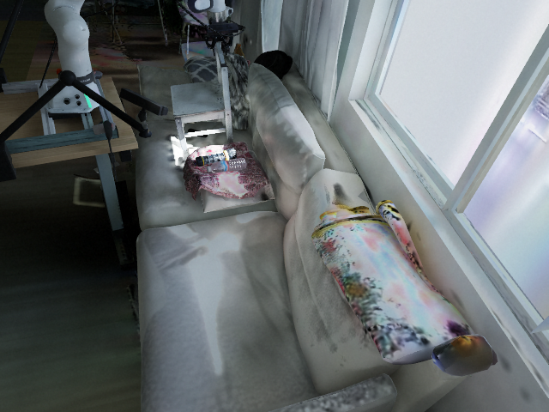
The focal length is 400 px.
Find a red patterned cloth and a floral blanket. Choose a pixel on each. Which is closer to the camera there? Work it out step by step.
Red patterned cloth: at (234, 187), depth ≈ 182.3 cm
Floral blanket: at (393, 307), depth ≈ 114.0 cm
Compare the depths: 114.0 < 182.3
Answer: floral blanket
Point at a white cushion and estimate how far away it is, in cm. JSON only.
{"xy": [218, 202], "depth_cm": 179.0}
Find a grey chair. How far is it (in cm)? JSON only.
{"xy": [196, 107], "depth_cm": 204.2}
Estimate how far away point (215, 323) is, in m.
1.465
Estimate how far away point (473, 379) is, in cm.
116.3
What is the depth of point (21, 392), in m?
1.641
